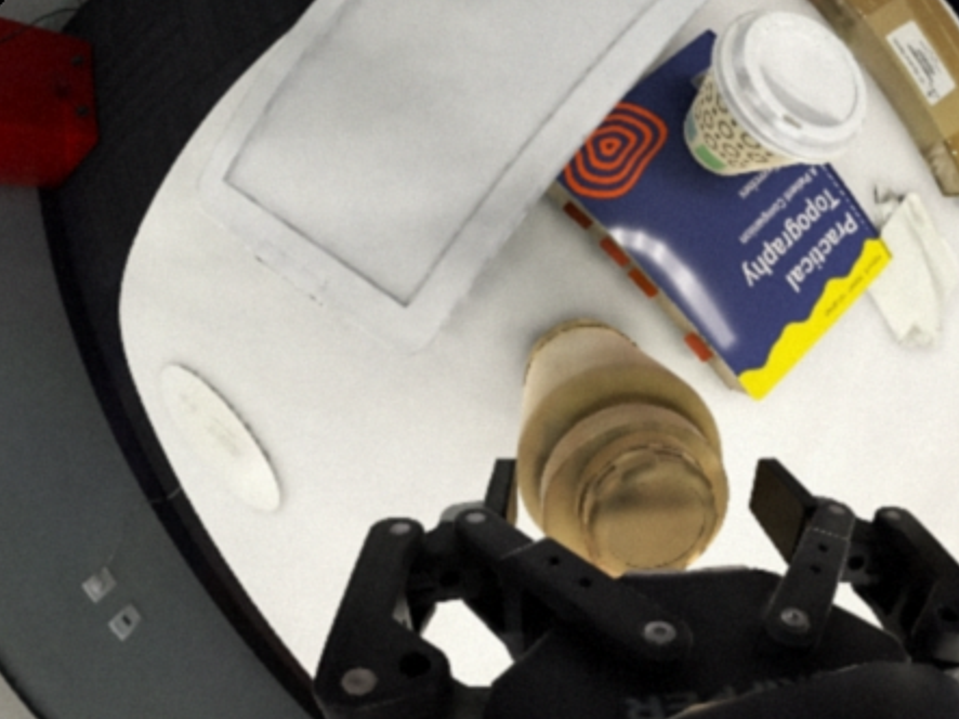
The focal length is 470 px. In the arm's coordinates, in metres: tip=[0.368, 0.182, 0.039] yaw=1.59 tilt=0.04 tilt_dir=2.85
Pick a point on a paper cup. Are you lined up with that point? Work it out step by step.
Paper cup: pixel (706, 141)
Where the gripper would land: (632, 464)
Offset right in the picture ~ 0.068 m
Offset up in the picture ~ 0.162 m
Picture right, in the arm's axes = (cos(yaw), sin(yaw)) = (cos(1.59), sin(1.59)) = (-0.019, 1.000)
Picture up, in the arm's axes = (-sin(yaw), cos(yaw)) = (-1.000, -0.019)
Move = offset right * picture right + offset up * picture up = 0.068 * (-0.019, 1.000) + 0.162 * (-1.000, -0.019) = (-0.163, 0.065) m
Target = tip + move = (0.368, 0.182) + (-0.163, 0.065) = (0.205, 0.247) m
Distance to move = sqrt((-0.163)**2 + 0.065**2) = 0.175 m
Lined up (within 0.02 m)? 0.175 >= 0.02, so no
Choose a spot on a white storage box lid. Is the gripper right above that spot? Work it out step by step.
White storage box lid: pixel (384, 66)
Where the gripper would land: (632, 464)
Offset right in the picture ~ -0.127 m
Offset up in the picture ~ 0.202 m
Picture right, in the arm's axes = (cos(yaw), sin(yaw)) = (cos(1.59), sin(1.59)) = (-0.019, 1.000)
Picture up, in the arm's axes = (-sin(yaw), cos(yaw)) = (-1.000, -0.019)
Move = offset right * picture right + offset up * picture up = -0.127 * (-0.019, 1.000) + 0.202 * (-1.000, -0.019) = (-0.200, -0.131) m
Target = tip + move = (0.368, 0.182) + (-0.200, -0.131) = (0.168, 0.051) m
Distance to move = sqrt((-0.200)**2 + (-0.131)**2) = 0.239 m
Lined up (within 0.02 m)? 0.239 >= 0.02, so no
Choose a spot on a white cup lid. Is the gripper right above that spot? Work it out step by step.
White cup lid: pixel (819, 120)
Where the gripper would land: (632, 464)
Offset right in the picture ~ 0.098 m
Offset up in the picture ~ 0.157 m
Picture right, in the arm's axes = (cos(yaw), sin(yaw)) = (cos(1.59), sin(1.59)) = (-0.019, 1.000)
Picture up, in the arm's axes = (-sin(yaw), cos(yaw)) = (-1.000, -0.019)
Move = offset right * picture right + offset up * picture up = 0.098 * (-0.019, 1.000) + 0.157 * (-1.000, -0.019) = (-0.159, 0.095) m
Target = tip + move = (0.368, 0.182) + (-0.159, 0.095) = (0.209, 0.277) m
Distance to move = sqrt((-0.159)**2 + 0.095**2) = 0.185 m
Lined up (within 0.02 m)? 0.185 >= 0.02, so no
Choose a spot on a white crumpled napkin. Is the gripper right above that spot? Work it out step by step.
White crumpled napkin: pixel (925, 273)
Where the gripper would land: (632, 464)
Offset right in the picture ~ 0.339 m
Offset up in the picture ~ 0.106 m
Picture right, in the arm's axes = (cos(yaw), sin(yaw)) = (cos(1.59), sin(1.59)) = (-0.019, 1.000)
Picture up, in the arm's axes = (-sin(yaw), cos(yaw)) = (-1.000, -0.019)
Move = offset right * picture right + offset up * picture up = 0.339 * (-0.019, 1.000) + 0.106 * (-1.000, -0.019) = (-0.112, 0.337) m
Target = tip + move = (0.368, 0.182) + (-0.112, 0.337) = (0.256, 0.519) m
Distance to move = sqrt((-0.112)**2 + 0.337**2) = 0.355 m
Lined up (within 0.02 m)? 0.355 >= 0.02, so no
